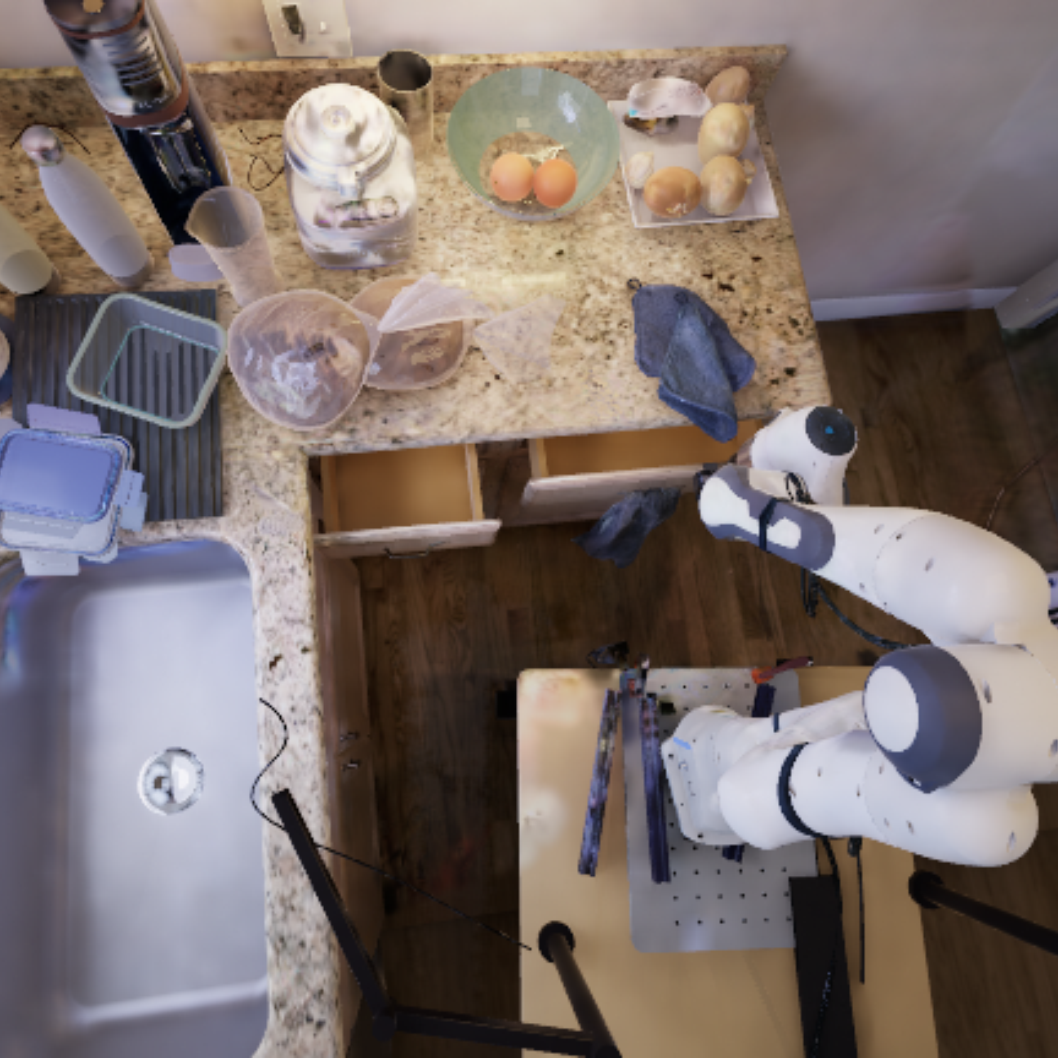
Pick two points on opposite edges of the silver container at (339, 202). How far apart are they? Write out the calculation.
Real size ~ 20.3 cm
Edges: (286, 182), (415, 170)
Apparent size = sqrt((415 - 286)**2 + (182 - 170)**2) = 130 px
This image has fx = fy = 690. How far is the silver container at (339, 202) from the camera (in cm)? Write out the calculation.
Distance = focal length * real size / apparent size = 690 * 20.3 / 130 = 107.7 cm
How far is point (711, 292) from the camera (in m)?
1.238
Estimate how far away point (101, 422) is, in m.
1.084
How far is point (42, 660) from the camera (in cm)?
120.1
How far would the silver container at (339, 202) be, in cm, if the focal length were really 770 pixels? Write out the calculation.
Distance = focal length * real size / apparent size = 770 * 20.3 / 130 = 120.2 cm
